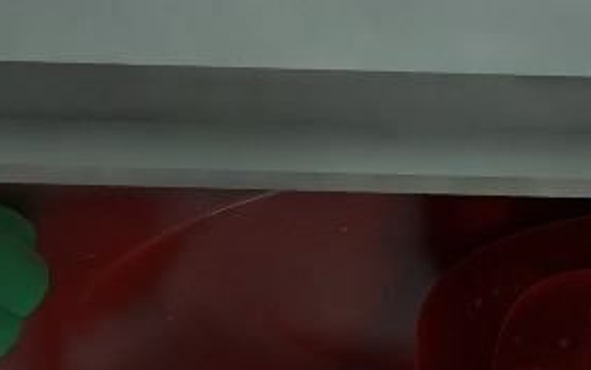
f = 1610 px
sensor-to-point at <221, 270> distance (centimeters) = 25.4
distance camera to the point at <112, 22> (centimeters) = 11.2
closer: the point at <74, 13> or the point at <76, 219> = point at <74, 13>
